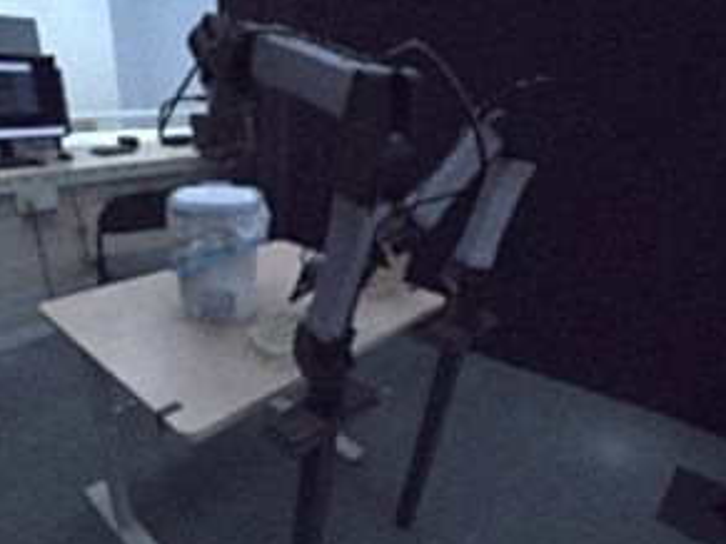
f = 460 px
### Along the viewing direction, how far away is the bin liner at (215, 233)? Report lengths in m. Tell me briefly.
0.87 m, roughly.

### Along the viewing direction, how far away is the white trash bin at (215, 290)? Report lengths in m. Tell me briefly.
0.92 m, roughly.

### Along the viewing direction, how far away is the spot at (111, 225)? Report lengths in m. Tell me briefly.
1.54 m, roughly.

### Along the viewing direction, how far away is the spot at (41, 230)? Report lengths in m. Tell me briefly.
1.80 m, roughly.

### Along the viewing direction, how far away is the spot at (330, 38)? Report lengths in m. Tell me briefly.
2.34 m, roughly.

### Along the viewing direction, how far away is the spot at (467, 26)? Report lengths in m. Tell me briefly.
2.08 m, roughly.

